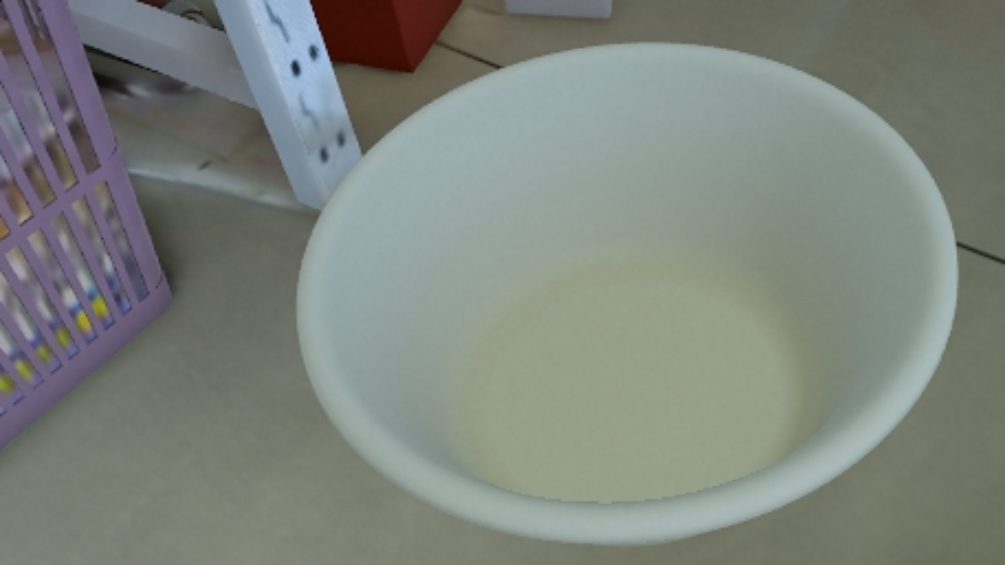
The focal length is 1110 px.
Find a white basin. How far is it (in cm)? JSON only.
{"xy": [643, 212], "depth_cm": 61.6}
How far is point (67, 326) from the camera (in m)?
0.60
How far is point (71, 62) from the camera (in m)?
0.52
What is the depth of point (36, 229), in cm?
55.2
